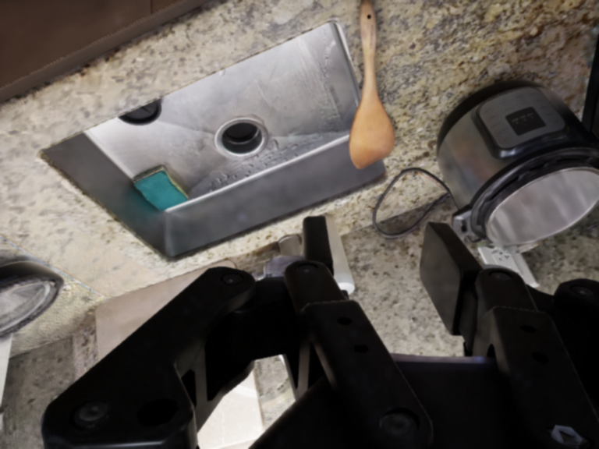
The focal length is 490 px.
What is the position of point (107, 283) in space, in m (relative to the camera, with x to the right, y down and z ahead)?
(-0.433, 0.133, 1.094)

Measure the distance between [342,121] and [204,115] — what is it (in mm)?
296

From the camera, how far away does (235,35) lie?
683 millimetres

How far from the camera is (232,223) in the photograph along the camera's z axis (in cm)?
108.6

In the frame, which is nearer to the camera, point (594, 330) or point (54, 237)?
point (594, 330)

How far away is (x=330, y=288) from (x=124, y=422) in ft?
0.18

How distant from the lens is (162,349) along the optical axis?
94 mm

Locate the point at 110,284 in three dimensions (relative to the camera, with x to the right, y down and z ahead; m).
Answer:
(-0.428, 0.135, 1.099)

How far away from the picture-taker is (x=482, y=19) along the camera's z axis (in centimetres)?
73.8

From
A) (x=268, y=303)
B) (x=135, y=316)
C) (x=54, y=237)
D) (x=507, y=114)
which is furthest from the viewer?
(x=135, y=316)

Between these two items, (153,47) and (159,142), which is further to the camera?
(159,142)

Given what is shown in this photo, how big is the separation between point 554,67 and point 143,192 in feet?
2.78

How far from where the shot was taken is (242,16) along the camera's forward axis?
2.177 ft

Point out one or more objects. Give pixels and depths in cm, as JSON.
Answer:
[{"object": "cooker power cord", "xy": [408, 169], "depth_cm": 96.3}, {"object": "cooking pot", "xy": [561, 202], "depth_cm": 87.4}, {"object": "wooden spatula", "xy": [373, 146], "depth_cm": 89.1}]

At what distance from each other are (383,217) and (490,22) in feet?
1.54

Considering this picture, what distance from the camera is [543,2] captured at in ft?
2.41

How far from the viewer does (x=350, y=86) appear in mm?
981

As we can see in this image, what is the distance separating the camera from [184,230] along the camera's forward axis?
1125mm
